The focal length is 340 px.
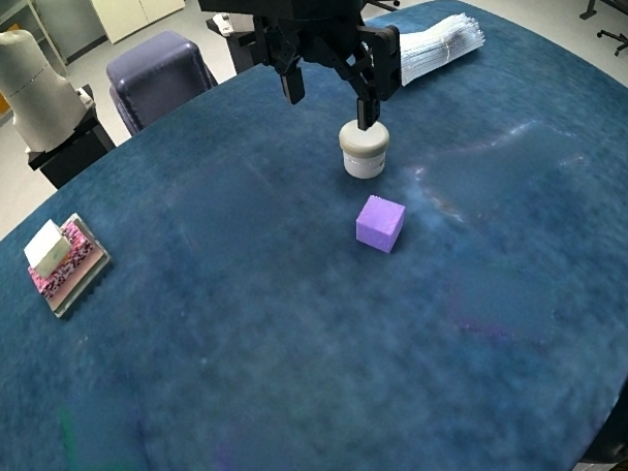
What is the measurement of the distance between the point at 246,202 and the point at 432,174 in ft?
0.72

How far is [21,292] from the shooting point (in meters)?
0.36

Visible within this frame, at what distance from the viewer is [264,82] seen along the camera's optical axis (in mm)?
526

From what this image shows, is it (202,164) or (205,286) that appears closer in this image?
(205,286)

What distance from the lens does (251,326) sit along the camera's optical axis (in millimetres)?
307

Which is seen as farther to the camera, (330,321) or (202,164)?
(202,164)

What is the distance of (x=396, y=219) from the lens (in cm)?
31.2

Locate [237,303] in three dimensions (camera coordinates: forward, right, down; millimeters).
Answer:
(322, -75, 66)

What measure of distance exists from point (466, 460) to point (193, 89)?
0.81m

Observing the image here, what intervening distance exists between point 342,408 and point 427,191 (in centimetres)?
24.5

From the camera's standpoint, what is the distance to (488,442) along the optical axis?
0.735 ft

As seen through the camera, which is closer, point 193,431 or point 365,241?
point 193,431

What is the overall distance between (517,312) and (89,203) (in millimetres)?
561

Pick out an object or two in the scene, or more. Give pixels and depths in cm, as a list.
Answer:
- pink patterned box (80, 247): 33.9 cm
- purple cube (374, 217): 31.6 cm
- white block (45, 241): 31.5 cm
- white jar (369, 168): 37.2 cm
- digital scale (88, 273): 34.3 cm

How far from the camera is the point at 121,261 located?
36.5 cm

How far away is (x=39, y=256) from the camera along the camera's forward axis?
304mm

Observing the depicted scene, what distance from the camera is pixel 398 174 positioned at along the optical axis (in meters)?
0.39

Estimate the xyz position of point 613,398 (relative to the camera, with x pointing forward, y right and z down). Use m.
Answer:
(0.215, 0.293, 0.159)
